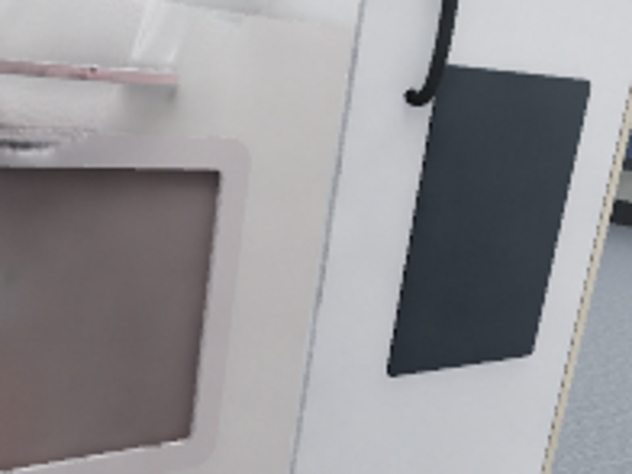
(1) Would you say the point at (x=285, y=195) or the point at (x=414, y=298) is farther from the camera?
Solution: point at (x=414, y=298)
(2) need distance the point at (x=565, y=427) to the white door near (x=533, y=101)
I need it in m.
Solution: 0.939
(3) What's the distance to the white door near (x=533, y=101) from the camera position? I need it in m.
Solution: 0.602
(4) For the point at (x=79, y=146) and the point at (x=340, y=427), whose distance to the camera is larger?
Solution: point at (x=340, y=427)
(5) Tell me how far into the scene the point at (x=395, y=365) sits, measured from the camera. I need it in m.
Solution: 0.576
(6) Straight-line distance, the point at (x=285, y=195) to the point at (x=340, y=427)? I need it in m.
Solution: 0.169
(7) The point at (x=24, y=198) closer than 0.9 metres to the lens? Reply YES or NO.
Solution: YES.
